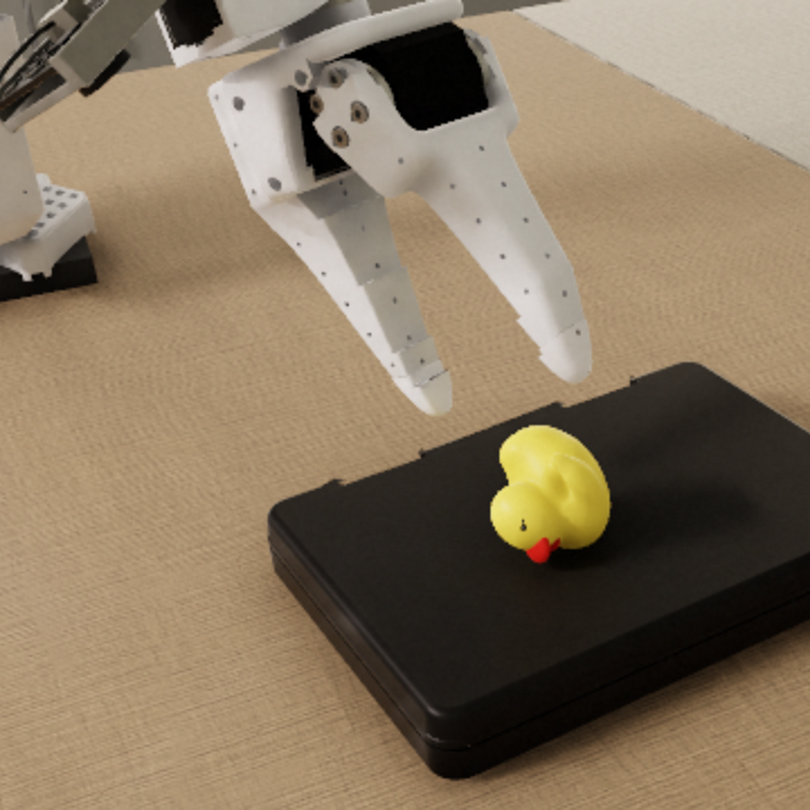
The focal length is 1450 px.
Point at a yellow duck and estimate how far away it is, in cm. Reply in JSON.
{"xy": [554, 502], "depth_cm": 36.9}
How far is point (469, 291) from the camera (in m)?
0.572
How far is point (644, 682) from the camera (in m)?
0.357
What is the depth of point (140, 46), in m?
2.109
